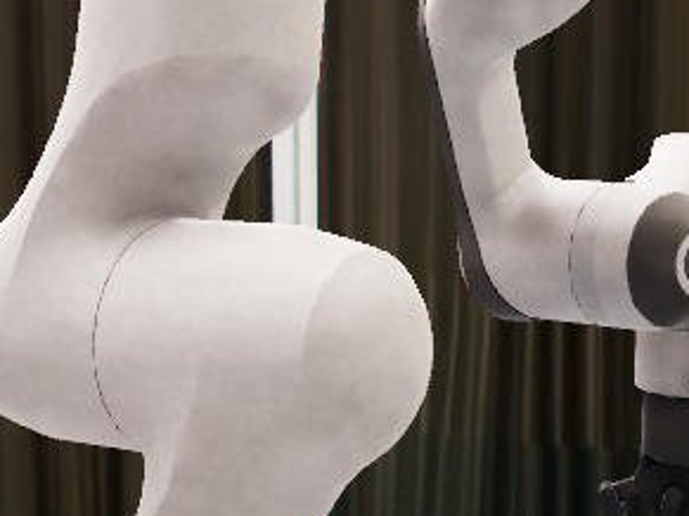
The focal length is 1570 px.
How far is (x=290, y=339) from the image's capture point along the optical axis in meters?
0.640

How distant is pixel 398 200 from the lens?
1.781 m

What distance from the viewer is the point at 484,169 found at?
103.1cm

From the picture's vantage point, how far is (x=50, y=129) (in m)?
1.823

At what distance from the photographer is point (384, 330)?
25.65 inches

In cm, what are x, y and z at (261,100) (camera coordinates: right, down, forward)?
(-3.6, -7.0, 70.6)

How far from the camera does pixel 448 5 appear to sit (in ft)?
3.071

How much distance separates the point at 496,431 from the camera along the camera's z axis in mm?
1777

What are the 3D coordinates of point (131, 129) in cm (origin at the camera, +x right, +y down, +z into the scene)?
(-9.4, -5.7, 70.5)

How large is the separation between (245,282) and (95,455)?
1236 mm

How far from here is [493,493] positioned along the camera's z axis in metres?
1.784

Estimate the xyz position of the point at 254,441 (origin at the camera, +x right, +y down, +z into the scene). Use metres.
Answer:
(-0.038, 0.077, 0.657)

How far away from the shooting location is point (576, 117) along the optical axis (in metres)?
1.725
